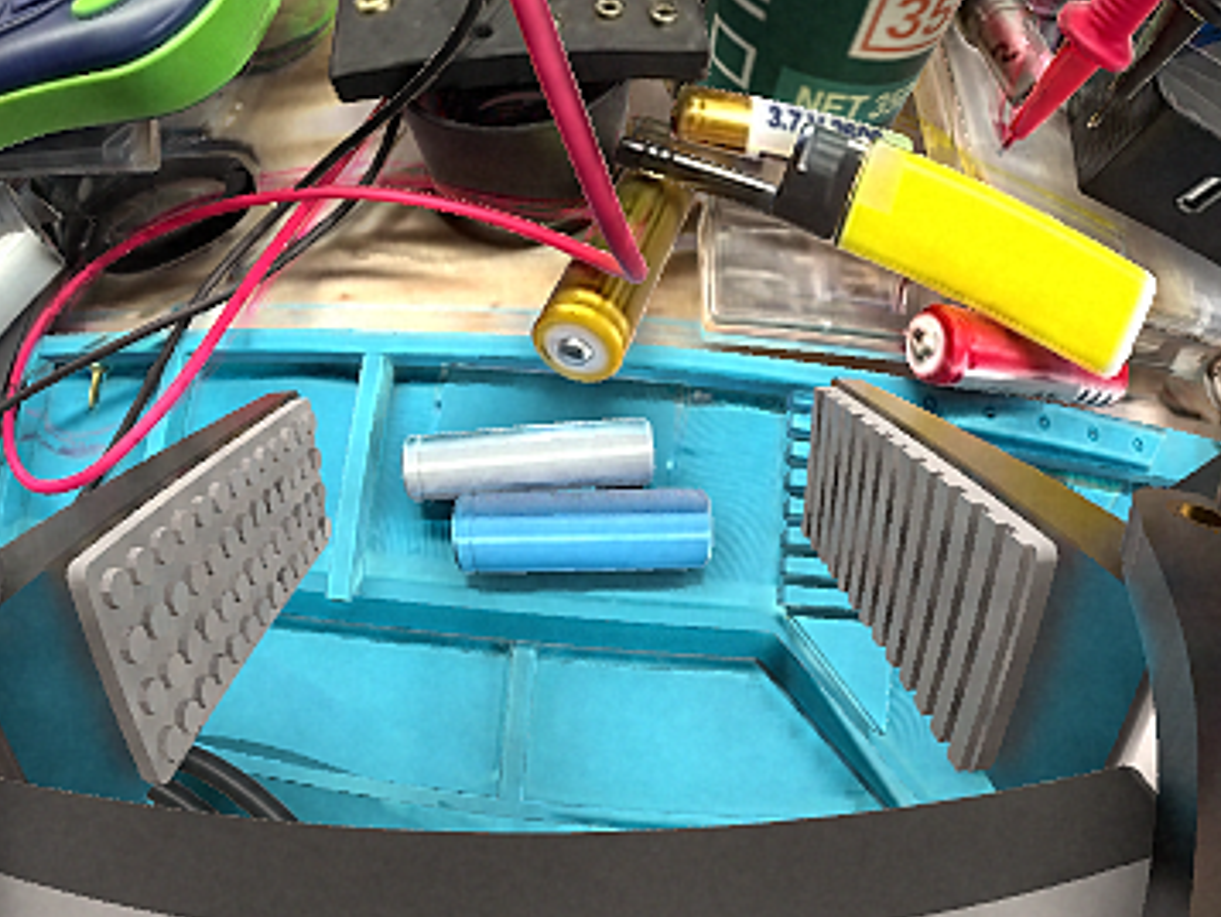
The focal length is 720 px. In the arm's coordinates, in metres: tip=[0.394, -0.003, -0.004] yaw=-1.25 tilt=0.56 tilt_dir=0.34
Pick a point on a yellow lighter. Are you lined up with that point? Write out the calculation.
Yellow lighter: pixel (1027, 285)
Going straight down, the gripper lands at: (571, 497)
Error right in the image ≈ 0.091 m
Error up in the image ≈ 0.036 m
Image right, in the arm's axes = (cos(yaw), sin(yaw)) = (cos(-1.25), sin(-1.25)) = (0.315, -0.949)
Image up, in the arm's axes = (-sin(yaw), cos(yaw)) = (0.949, 0.315)
Move = error right · image right + error up · image up = 0.091 · (0.315, -0.949) + 0.036 · (0.949, 0.315) = (0.063, -0.075) m
Goal = tip + move = (0.394, -0.003) + (0.063, -0.075) = (0.457, -0.078) m
Length of the move = √(0.063² + (-0.075)²) = 0.098 m
Lined up (within 0.02 m)? 0.098 ≥ 0.02, so no
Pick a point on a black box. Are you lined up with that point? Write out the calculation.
Black box: pixel (1195, 155)
Going straight down, the gripper lands at: (571, 497)
Error right in the image ≈ 0.131 m
Error up in the image ≈ 0.061 m
Image right, in the arm's axes = (cos(yaw), sin(yaw)) = (cos(-1.25), sin(-1.25)) = (0.315, -0.949)
Image up, in the arm's axes = (-sin(yaw), cos(yaw)) = (0.949, 0.315)
Move = error right · image right + error up · image up = 0.131 · (0.315, -0.949) + 0.061 · (0.949, 0.315) = (0.099, -0.105) m
Goal = tip + move = (0.394, -0.003) + (0.099, -0.105) = (0.493, -0.108) m
Length of the move = √(0.099² + (-0.105)²) = 0.144 m
Lined up (within 0.02 m)? 0.144 ≥ 0.02, so no
